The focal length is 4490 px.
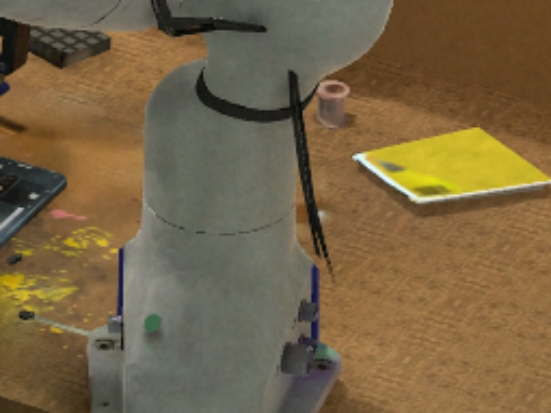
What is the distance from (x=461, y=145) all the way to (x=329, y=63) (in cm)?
52.4

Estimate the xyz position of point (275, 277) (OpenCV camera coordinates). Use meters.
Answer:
(0.000, 0.051, 3.207)

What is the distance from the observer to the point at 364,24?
3.057 metres

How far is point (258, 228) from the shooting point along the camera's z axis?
125.54 inches

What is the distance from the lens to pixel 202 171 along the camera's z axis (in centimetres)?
315.7

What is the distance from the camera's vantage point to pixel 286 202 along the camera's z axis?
126.00 inches

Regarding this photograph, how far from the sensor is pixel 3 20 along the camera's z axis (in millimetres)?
3402

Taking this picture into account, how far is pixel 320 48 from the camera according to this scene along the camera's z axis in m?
3.053

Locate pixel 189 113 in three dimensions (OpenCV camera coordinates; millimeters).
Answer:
(-60, -65, 3136)

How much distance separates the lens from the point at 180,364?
3170 mm

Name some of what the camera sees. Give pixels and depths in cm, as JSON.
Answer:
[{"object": "flat yellow square", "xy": [465, 176], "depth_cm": 353.5}]

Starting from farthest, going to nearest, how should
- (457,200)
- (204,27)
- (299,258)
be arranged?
(457,200) → (299,258) → (204,27)

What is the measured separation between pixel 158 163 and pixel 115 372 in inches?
6.99

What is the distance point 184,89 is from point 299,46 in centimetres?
12.9

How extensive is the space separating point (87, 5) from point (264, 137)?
0.267 m

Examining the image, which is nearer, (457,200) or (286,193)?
(286,193)

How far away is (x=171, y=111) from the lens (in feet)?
10.336
